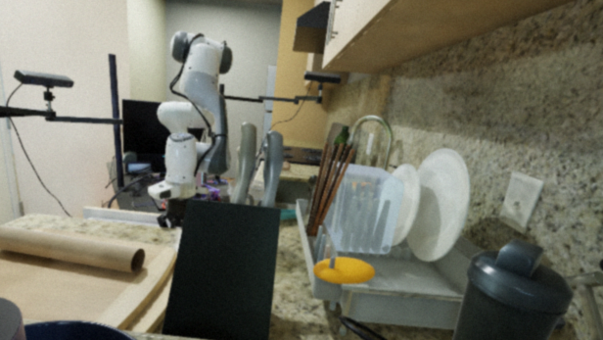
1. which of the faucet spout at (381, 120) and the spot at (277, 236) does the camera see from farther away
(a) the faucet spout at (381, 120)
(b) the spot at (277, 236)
a
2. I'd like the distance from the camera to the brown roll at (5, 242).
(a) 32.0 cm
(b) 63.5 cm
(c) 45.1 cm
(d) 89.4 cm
c
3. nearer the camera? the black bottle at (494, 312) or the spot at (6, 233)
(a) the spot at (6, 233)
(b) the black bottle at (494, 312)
b
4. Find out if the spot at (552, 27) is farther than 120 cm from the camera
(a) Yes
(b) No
b
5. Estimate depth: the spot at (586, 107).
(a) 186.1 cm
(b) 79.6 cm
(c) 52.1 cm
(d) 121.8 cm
c
